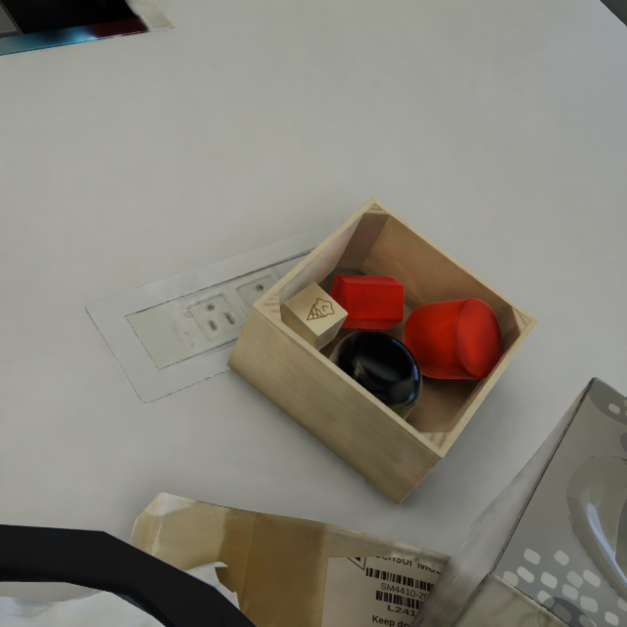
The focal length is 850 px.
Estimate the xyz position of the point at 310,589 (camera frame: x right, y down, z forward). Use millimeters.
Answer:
(-2, 128, 392)

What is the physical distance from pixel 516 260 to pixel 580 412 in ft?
1.07

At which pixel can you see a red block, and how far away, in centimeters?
(377,298), 53.5 centimeters

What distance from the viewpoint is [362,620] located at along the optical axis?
0.39 metres

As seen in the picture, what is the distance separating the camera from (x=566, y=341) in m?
0.61

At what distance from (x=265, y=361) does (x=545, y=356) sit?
220 millimetres

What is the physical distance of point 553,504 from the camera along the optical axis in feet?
0.99

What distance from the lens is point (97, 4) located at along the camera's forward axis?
2.208ft

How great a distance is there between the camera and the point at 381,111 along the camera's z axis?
70.3cm

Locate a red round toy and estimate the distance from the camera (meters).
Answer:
(458, 343), 0.502 meters

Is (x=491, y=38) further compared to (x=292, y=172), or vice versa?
(x=491, y=38)

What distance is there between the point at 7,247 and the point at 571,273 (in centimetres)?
41.0

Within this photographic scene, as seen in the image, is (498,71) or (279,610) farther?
(498,71)

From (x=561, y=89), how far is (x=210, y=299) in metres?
0.45

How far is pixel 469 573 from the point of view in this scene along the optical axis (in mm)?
330

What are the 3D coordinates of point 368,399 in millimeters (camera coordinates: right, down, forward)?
(29, 46, 451)

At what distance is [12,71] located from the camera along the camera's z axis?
23.71 inches

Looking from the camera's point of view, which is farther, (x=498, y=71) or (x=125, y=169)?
(x=498, y=71)

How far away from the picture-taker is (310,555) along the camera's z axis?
40.3 centimetres
